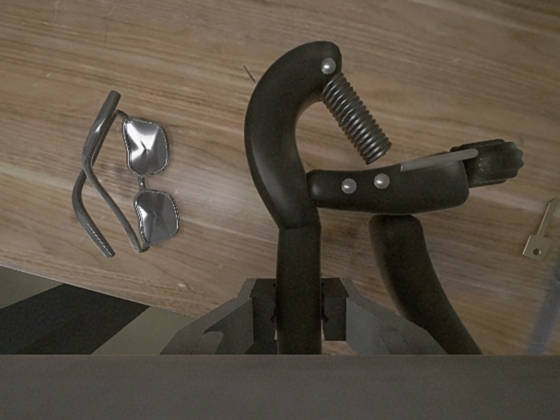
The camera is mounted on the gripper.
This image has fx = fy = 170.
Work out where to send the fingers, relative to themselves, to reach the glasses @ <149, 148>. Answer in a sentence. Your fingertips get to the glasses @ <149, 148> if you move the hand 6.2 inches to the left, 3.6 inches up and 4.1 inches forward.
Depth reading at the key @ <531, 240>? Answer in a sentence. From the viewpoint of this photo, the key @ <531, 240> is 7.2 inches away.
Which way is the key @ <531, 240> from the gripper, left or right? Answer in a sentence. The lateral correction needed for the key @ <531, 240> is to the right.
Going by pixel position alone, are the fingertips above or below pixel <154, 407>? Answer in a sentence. The fingertips appear above pixel <154, 407> in the picture.
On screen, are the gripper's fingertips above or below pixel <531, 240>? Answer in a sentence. The gripper's fingertips appear below pixel <531, 240> in the image.
